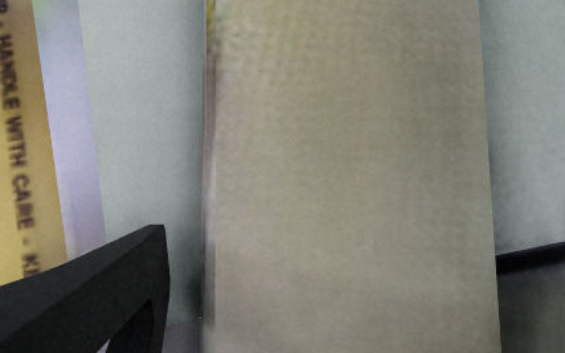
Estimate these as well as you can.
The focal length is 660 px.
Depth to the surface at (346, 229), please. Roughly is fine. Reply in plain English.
The surface at (346, 229) has a depth from the camera of 11 cm.

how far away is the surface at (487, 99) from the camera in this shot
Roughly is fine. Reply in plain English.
In camera coordinates, the surface at (487, 99) has a depth of 14 cm.

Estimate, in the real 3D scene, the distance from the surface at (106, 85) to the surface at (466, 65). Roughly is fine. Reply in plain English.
The estimated distance from the surface at (466, 65) to the surface at (106, 85) is 7 cm.

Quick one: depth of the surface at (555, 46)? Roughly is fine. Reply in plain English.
The z-distance from the camera to the surface at (555, 46) is 14 cm.

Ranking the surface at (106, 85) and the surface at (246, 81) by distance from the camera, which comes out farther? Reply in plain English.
Of the surface at (106, 85) and the surface at (246, 81), the one sitting further away is the surface at (106, 85).

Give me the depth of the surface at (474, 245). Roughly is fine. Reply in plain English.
From the viewpoint of this photo, the surface at (474, 245) is 11 cm away.

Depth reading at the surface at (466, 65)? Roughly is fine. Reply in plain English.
The distance from the camera to the surface at (466, 65) is 12 cm.

